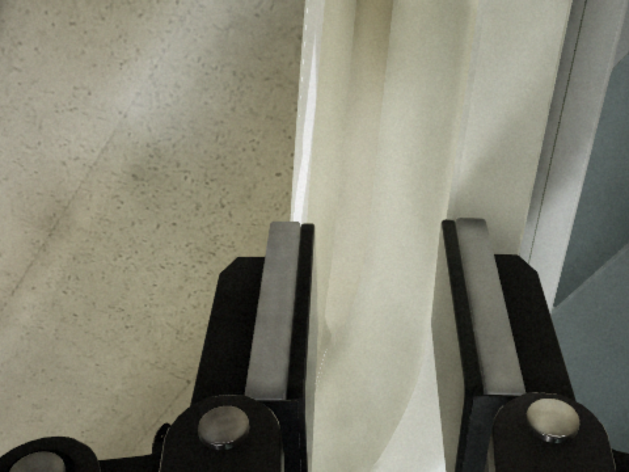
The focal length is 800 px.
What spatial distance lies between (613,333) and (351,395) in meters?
0.514

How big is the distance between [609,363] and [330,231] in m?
0.550

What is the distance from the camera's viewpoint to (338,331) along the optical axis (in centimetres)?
18.1

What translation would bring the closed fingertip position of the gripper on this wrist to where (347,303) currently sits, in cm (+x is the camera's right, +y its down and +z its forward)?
(-0.3, 0.9, 5.1)

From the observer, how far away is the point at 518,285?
111 mm

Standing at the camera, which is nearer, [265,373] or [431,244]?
[265,373]

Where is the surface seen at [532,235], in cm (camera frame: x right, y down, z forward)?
(3.7, 0.0, 13.4)

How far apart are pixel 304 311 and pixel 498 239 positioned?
0.037m

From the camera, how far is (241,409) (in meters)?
0.086

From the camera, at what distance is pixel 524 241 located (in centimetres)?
13.5

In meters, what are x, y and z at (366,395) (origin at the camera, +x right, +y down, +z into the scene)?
(0.011, 0.034, 0.168)

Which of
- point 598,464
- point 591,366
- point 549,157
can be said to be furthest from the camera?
point 591,366

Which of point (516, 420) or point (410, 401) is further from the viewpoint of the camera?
point (410, 401)

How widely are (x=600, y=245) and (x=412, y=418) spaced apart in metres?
0.753

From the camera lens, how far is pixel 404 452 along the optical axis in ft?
0.495

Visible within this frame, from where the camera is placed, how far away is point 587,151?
0.125m

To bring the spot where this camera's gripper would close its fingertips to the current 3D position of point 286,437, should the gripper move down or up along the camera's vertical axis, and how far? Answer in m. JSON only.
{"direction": "down", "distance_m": 0.017}

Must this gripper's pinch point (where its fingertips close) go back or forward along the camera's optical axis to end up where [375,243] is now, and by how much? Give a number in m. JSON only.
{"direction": "forward", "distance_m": 0.039}

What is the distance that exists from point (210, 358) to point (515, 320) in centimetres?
4.0

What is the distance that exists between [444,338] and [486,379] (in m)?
0.020

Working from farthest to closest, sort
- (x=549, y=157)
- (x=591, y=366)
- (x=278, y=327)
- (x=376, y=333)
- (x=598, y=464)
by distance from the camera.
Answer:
(x=591, y=366)
(x=376, y=333)
(x=549, y=157)
(x=278, y=327)
(x=598, y=464)

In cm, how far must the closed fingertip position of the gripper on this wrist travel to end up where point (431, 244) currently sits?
1.3

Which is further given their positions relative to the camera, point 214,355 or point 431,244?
point 431,244

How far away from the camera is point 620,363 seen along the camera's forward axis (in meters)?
0.647

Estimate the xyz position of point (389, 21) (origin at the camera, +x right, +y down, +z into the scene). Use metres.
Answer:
(0.013, -0.038, 0.141)

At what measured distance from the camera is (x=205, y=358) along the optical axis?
101 millimetres

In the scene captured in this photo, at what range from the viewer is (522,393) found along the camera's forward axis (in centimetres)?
8.8
